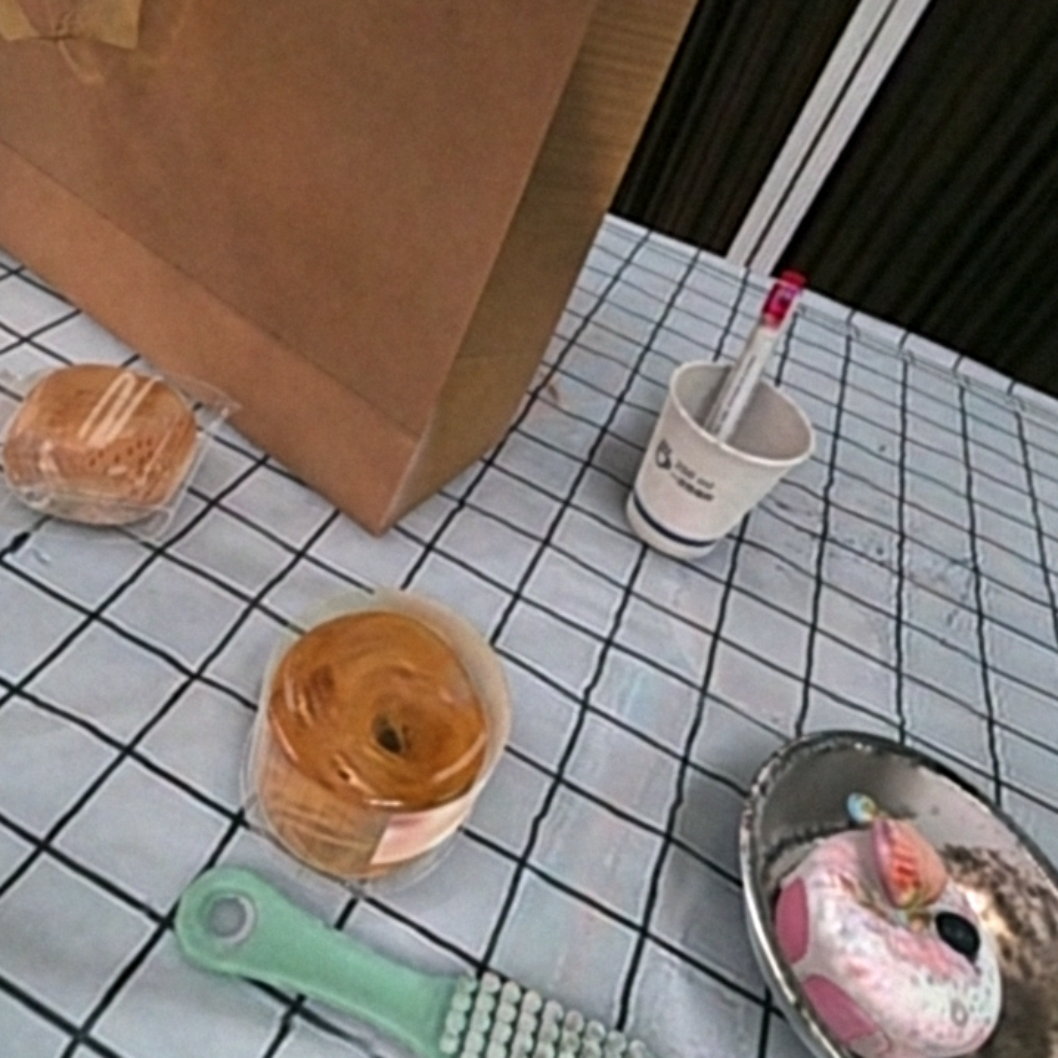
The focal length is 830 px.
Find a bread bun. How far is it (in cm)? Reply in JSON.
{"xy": [86, 456], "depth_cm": 32.7}
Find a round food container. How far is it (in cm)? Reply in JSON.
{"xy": [400, 738], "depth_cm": 25.7}
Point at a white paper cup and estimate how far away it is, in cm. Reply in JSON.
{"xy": [691, 492], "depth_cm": 40.9}
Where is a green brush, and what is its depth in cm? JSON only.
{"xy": [543, 1057], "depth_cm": 24.7}
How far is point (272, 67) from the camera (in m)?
0.322
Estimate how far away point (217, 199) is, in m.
0.370
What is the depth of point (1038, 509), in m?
0.576
